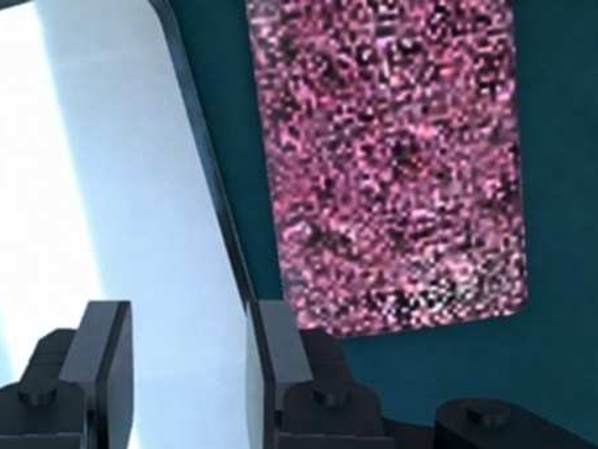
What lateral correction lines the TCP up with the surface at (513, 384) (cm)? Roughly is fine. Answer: 8 to the right
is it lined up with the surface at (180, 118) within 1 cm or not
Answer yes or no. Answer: No.
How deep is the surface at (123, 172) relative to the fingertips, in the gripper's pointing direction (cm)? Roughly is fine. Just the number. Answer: 8
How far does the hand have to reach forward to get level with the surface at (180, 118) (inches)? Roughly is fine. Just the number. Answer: 3
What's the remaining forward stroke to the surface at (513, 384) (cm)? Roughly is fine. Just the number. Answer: 9
